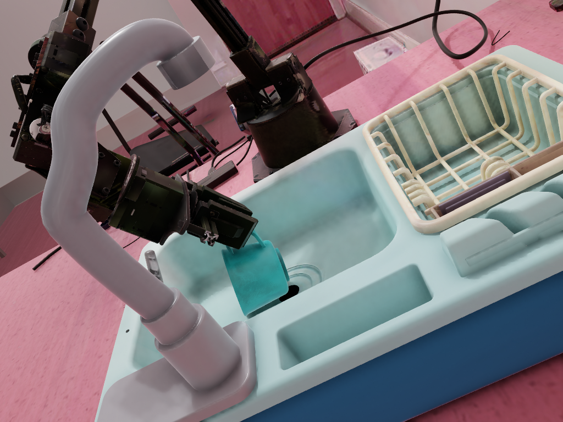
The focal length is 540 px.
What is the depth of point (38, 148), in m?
0.373
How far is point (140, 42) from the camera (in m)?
0.275
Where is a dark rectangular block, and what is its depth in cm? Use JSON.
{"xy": [220, 176], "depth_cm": 80.5}
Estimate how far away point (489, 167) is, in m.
0.383
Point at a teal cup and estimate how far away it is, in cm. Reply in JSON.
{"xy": [263, 268], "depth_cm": 44.8}
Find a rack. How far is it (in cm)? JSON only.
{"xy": [537, 168], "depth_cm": 32.9}
